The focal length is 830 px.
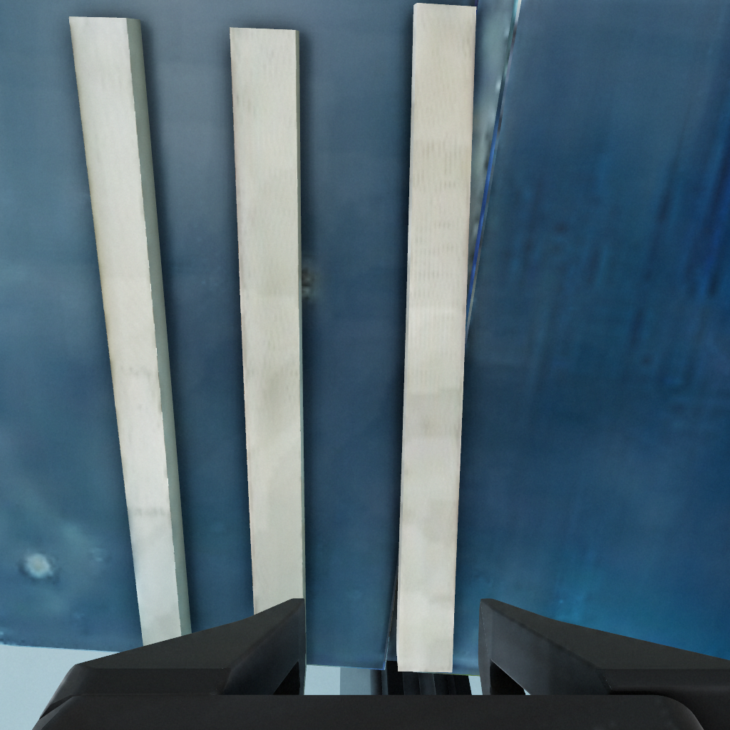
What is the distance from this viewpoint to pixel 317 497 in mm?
312

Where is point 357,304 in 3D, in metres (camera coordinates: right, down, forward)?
(-0.003, -0.021, 0.285)

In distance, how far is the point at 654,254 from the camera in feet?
0.919

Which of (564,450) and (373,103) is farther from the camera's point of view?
(564,450)

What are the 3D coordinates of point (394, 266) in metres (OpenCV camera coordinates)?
(0.010, -0.033, 0.280)

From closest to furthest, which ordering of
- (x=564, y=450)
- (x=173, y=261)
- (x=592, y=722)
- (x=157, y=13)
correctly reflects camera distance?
1. (x=592, y=722)
2. (x=157, y=13)
3. (x=173, y=261)
4. (x=564, y=450)

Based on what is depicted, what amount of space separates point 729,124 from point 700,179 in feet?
0.061

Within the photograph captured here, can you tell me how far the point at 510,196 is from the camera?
0.272m

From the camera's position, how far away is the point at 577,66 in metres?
0.258

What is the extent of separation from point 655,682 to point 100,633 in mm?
290

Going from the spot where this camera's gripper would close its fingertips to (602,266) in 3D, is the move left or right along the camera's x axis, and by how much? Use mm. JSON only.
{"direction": "right", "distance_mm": 75}

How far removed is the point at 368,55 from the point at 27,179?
0.117 metres

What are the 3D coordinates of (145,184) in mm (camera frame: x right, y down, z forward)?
(-68, -56, 258)

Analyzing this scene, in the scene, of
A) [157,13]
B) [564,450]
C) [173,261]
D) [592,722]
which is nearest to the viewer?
[592,722]

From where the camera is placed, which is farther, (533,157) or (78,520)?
(78,520)

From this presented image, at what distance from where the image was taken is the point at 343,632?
0.335 meters

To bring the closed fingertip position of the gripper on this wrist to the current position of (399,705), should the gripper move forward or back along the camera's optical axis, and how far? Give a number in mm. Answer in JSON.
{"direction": "back", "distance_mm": 81}

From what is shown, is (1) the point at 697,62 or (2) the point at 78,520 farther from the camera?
(2) the point at 78,520

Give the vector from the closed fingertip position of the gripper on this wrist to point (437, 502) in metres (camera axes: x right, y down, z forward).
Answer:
(0.020, -0.004, 0.129)

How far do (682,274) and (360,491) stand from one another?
0.455ft

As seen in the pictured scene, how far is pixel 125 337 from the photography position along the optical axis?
0.270 m

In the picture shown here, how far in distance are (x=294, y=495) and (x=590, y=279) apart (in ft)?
0.418

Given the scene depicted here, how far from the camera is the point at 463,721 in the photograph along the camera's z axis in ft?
0.279

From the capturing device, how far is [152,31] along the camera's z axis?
0.253 m

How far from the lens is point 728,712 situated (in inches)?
3.53

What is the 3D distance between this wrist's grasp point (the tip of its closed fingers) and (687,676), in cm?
8.4

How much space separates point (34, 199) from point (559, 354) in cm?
18.5
